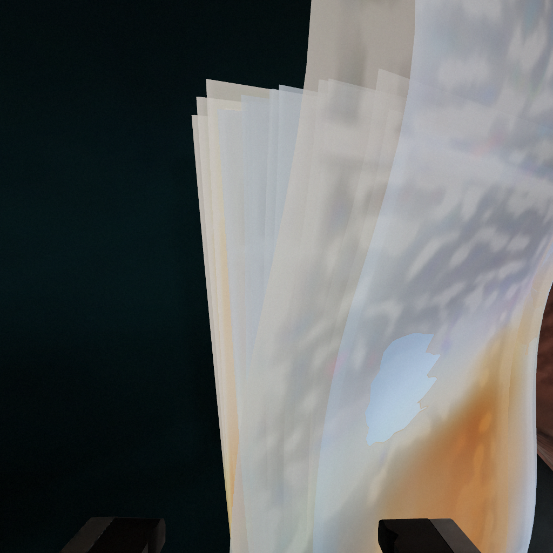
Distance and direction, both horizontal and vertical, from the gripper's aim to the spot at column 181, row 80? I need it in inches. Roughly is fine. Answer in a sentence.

For a straight-on approach to the spot at column 181, row 80, shift the end effector 1 inch to the left and 4 inches up.

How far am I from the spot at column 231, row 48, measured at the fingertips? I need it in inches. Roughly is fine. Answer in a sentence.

Measured at the fingertips, my distance to the spot at column 231, row 48 is 5 inches.

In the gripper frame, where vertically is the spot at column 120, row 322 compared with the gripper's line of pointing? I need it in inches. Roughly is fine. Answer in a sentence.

To bring the jaws onto the spot at column 120, row 322 vertically in the wrist view, the gripper should travel 2 inches up.

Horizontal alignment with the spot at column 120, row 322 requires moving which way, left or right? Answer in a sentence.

To reach the spot at column 120, row 322, the hand has to go left.

